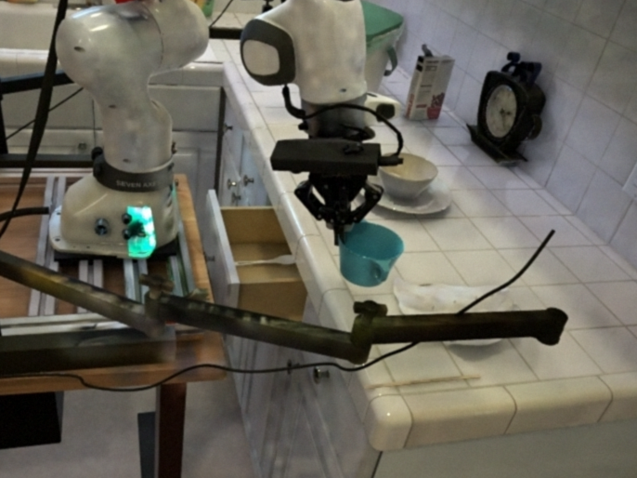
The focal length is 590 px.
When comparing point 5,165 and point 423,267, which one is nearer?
point 423,267

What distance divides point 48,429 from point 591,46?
4.350 ft

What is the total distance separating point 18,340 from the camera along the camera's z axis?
78.4cm

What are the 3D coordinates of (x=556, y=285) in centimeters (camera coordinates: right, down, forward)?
(41.7, 8.2, 109.2)

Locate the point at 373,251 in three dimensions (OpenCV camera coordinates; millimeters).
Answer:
(84, 20, 935)

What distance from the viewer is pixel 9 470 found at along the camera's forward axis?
5.173 feet

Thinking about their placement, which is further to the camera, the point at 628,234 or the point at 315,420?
the point at 628,234

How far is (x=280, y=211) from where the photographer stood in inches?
47.66

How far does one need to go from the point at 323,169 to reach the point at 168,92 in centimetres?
121.7

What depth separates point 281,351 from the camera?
1296 mm

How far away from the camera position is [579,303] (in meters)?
1.055

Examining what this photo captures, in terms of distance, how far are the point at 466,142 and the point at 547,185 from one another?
253 mm

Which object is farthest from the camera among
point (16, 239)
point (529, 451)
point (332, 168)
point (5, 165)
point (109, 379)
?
point (5, 165)

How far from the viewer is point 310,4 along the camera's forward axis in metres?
0.701

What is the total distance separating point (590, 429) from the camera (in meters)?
0.955

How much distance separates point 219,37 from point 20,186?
2.433ft

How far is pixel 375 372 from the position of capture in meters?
0.833
